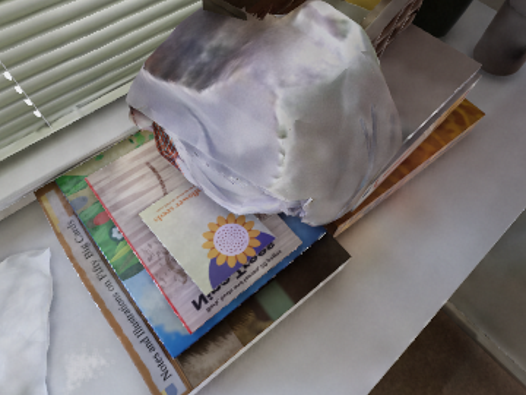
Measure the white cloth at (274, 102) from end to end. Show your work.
Actual size ≈ 23.8 cm
Endpoints: (186, 17), (365, 190)
Size in the image = √((365 - 186)² + (190 - 17)²) = 249 px
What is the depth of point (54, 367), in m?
0.381
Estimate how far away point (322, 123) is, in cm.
27.5
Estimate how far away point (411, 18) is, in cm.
48.3
